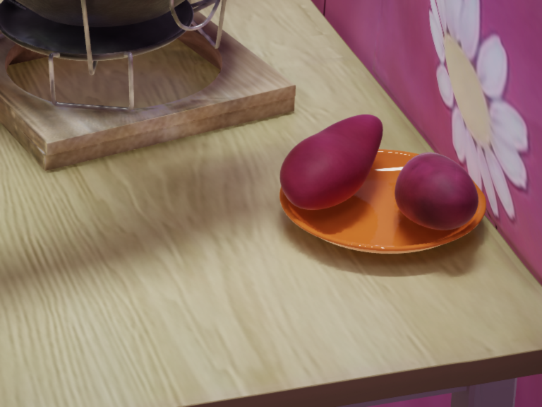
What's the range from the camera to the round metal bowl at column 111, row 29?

1.77 m

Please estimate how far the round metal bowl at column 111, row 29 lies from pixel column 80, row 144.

0.13 m

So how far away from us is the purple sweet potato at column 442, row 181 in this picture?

1.54 m

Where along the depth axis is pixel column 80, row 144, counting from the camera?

1.69 m

